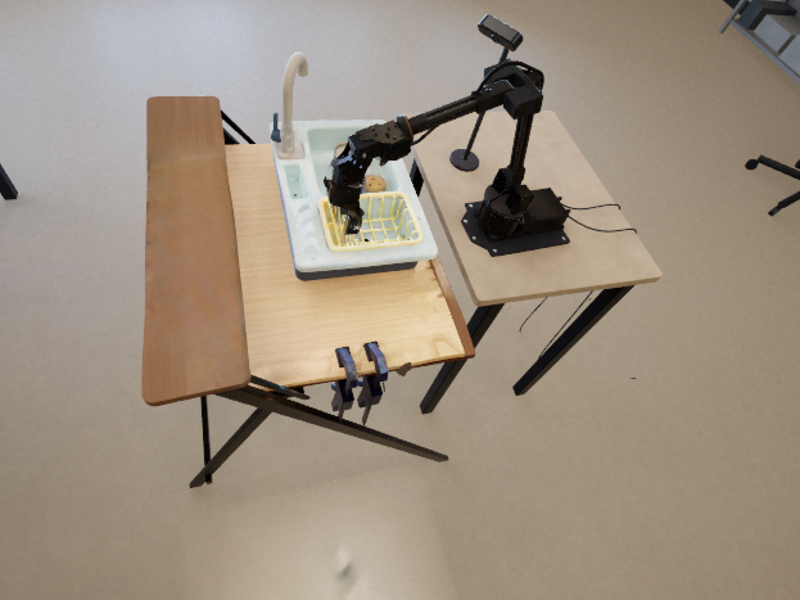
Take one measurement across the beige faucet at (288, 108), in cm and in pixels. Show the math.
Physical span ≈ 18.4 cm
Edge pixels: (281, 150), (298, 52)
Span in pixels = √((298 - 281)² + (150 - 52)²) = 99 px
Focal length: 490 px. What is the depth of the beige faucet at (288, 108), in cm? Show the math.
Depth = focal length · physical span / span in pixels = 490 · 18.4 / 99 = 91.1 cm
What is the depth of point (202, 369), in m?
0.692
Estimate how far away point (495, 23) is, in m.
0.914
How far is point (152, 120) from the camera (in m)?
0.958
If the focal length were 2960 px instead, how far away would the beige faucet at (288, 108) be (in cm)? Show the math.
Depth = focal length · physical span / span in pixels = 2960 · 18.4 / 99 = 550.1 cm
